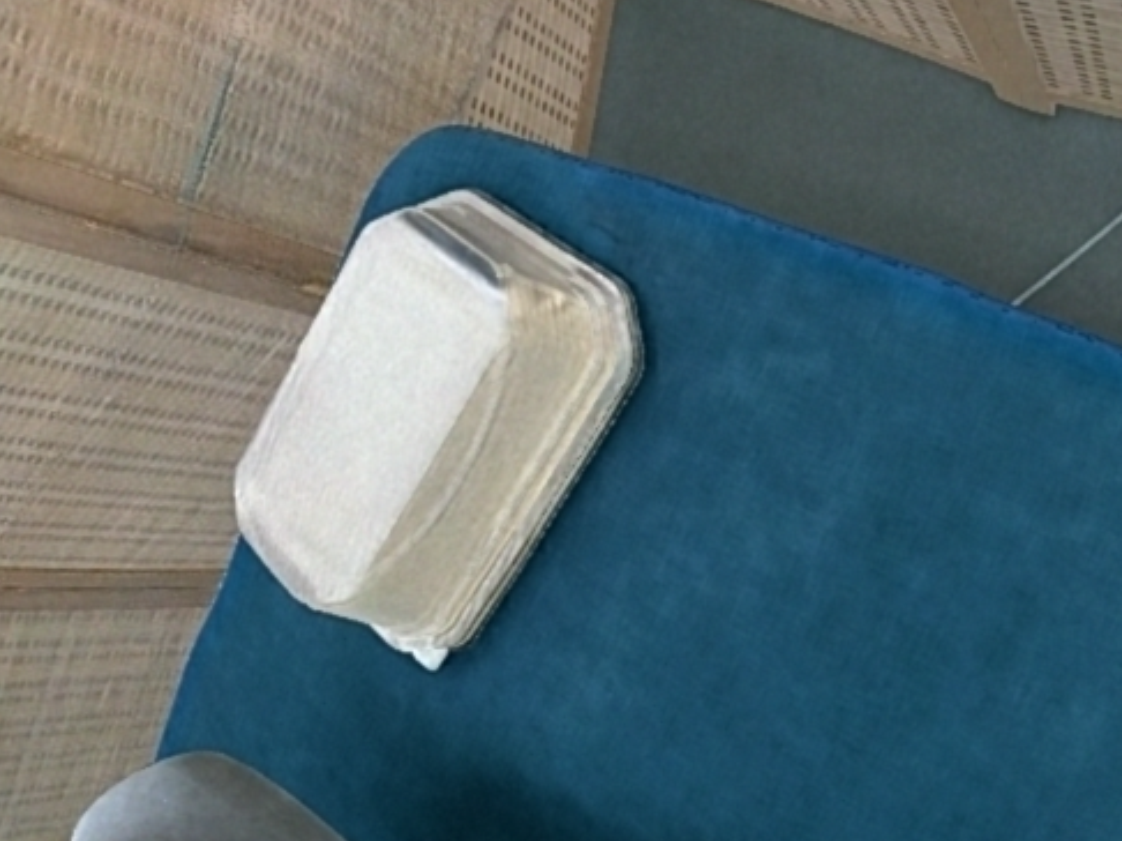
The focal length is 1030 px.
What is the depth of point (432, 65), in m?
1.025
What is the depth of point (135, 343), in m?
0.840
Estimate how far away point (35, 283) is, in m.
0.729
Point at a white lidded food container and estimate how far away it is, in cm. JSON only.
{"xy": [483, 437], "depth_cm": 37.6}
